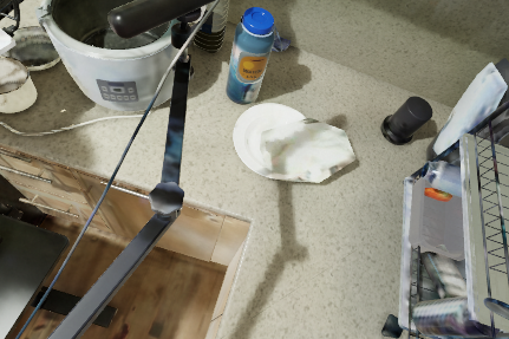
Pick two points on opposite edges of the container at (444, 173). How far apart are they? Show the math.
Real span ≈ 6.7 cm
Endpoints: (439, 189), (448, 163)
Span in pixels = sqrt((448 - 439)^2 + (189 - 163)^2) = 28 px
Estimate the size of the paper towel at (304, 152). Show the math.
Real span ≈ 23.4 cm
Endpoints: (267, 163), (348, 139)
Span in pixels = sqrt((348 - 267)^2 + (163 - 139)^2) = 84 px
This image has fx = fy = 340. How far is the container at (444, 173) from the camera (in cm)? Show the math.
Distance = focal length * real span / span in pixels = 340 * 6.7 / 28 = 81.4 cm
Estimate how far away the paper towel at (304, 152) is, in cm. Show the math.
Distance = focal length * real span / span in pixels = 340 * 23.4 / 84 = 94.7 cm
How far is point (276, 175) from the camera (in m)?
0.843
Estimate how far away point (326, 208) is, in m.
0.873
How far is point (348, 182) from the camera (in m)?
0.931
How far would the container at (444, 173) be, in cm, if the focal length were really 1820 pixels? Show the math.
Distance = focal length * real span / span in pixels = 1820 * 6.7 / 28 = 435.5 cm
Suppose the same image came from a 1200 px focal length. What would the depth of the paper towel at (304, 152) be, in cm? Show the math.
Distance = focal length * real span / span in pixels = 1200 * 23.4 / 84 = 334.3 cm
